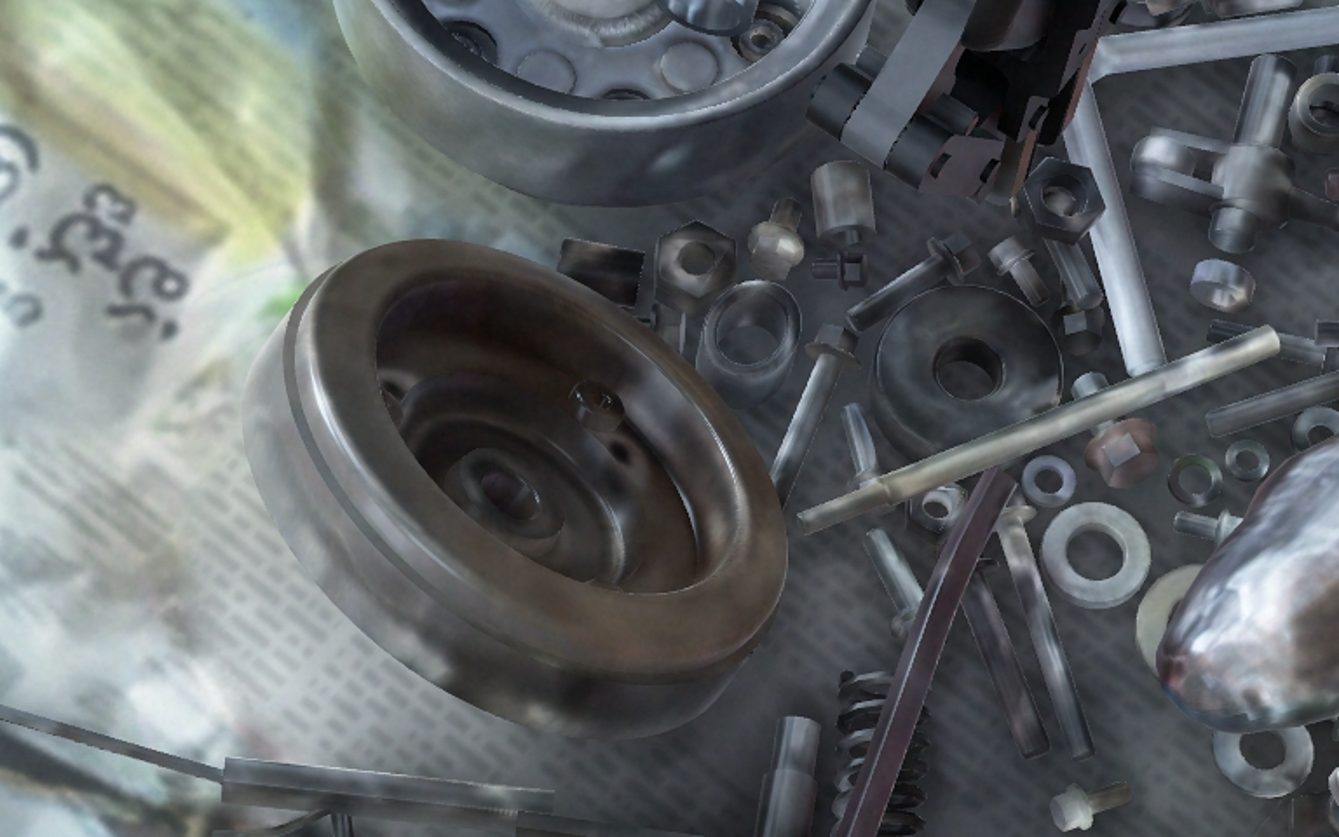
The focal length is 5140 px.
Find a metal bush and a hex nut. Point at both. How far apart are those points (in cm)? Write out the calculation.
Metal bush: at (776, 302), depth ~ 105.8 cm
Hex nut: at (1076, 180), depth ~ 106.9 cm
Offset across the image ~ 6.8 cm
Depth offset = 106.9 - 105.8 = 1.1 cm
Distance = sqrt(offset across the image**2 + depth offset**2) = sqrt(6.8**2 + 1.1**2) = 6.9 cm
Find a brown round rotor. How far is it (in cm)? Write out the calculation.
Pixel: (586, 567)
Edge pixels: (286, 314), (745, 662)
Span in the image = sqrt((745 - 286)**2 + (662 - 314)**2) = 576 px
Real span ~ 11.1 cm
Depth = focal length * real span / span in the image = 5140 * 11.1 / 576 = 99.1 cm
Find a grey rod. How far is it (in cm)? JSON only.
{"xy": [1223, 417], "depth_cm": 106.5}
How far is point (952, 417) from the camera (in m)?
1.055
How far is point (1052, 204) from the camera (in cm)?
107.5
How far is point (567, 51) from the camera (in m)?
1.065
